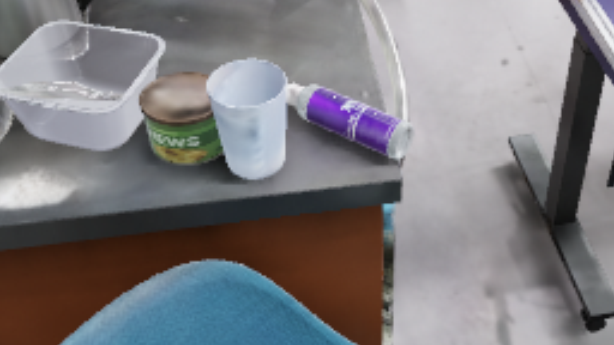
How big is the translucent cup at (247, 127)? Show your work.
Actual size ≈ 13.7 cm
Opposite edges: (247, 60), (247, 176)
Size in the image = 176 − 60 = 116 px
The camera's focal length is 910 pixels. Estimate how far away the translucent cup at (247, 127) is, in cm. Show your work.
Depth = focal length × actual size / size in the image = 910 × 13.7 / 116 = 107.5 cm
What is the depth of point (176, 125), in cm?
104.9
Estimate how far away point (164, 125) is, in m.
1.056
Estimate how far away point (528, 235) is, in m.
2.175
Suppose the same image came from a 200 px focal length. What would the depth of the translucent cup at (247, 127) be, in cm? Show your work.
Depth = focal length × actual size / size in the image = 200 × 13.7 / 116 = 23.6 cm
